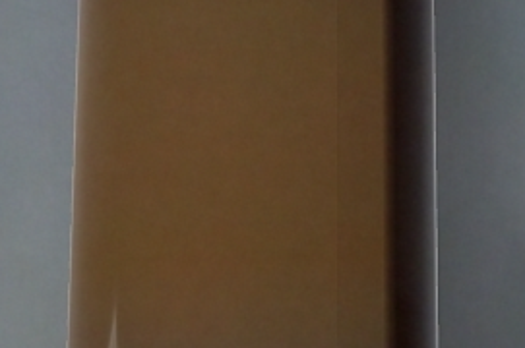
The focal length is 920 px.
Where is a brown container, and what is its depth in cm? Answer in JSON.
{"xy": [258, 205], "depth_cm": 13.5}
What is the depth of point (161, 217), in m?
0.137
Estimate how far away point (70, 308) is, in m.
0.153
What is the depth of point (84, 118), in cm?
15.2
